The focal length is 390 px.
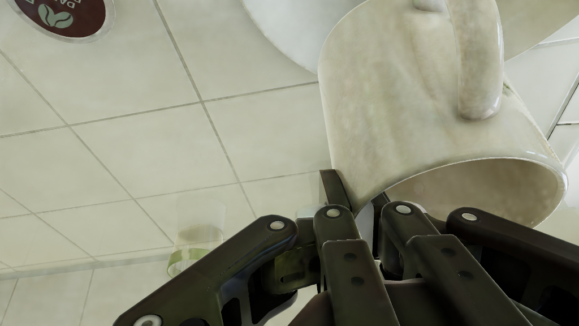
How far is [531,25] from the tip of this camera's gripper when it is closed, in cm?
16.7

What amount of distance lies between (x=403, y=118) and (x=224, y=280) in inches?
3.18

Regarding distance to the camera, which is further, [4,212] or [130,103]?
[4,212]

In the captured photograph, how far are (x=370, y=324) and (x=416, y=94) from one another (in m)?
0.089

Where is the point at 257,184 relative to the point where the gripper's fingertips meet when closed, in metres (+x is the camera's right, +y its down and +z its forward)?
(-0.055, 0.010, 0.221)

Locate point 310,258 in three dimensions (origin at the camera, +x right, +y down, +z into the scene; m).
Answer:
(0.006, 0.029, 0.119)

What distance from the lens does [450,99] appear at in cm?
13.2

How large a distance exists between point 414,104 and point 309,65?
0.116 metres

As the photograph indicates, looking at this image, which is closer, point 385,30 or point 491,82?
point 491,82

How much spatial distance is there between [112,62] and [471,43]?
234 mm

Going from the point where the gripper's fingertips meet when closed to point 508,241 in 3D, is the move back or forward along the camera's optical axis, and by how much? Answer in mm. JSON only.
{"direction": "back", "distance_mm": 62}

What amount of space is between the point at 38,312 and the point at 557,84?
605 mm

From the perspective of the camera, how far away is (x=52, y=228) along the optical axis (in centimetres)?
43.6

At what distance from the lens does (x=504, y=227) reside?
11.2cm

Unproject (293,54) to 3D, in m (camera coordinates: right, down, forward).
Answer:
(0.003, -0.064, 0.233)

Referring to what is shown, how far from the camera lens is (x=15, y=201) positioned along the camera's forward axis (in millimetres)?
391

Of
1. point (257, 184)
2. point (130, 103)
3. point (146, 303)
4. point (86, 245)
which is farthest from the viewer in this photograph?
point (86, 245)

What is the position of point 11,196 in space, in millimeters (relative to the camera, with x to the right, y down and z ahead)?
(-272, 32, 382)

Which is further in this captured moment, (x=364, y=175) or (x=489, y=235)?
(x=364, y=175)

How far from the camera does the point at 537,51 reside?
0.279 m

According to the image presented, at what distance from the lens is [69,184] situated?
37.3 cm

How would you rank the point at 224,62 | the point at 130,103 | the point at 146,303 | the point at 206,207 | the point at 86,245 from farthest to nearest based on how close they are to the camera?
the point at 86,245 > the point at 206,207 > the point at 130,103 > the point at 224,62 > the point at 146,303

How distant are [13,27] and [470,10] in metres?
0.261

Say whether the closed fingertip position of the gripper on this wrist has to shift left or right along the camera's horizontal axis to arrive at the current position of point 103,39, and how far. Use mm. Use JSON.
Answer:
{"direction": "left", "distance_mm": 143}

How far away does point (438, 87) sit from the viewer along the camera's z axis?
0.136m

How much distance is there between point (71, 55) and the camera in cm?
26.0

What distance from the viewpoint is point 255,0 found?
0.678 feet
